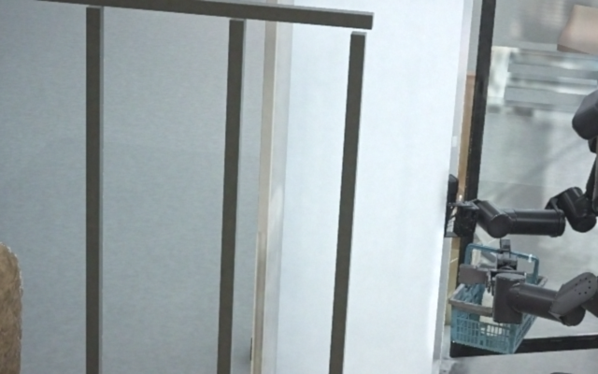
From the camera's viewpoint, the closer of the point at 249,281 and the point at 266,152 is the point at 266,152.
The depth of the point at 385,113 is 394 centimetres.
From the lens, the point at 187,353 is about 502 centimetres away.
The camera's distance to the point at 377,47 comes out to 388 centimetres.
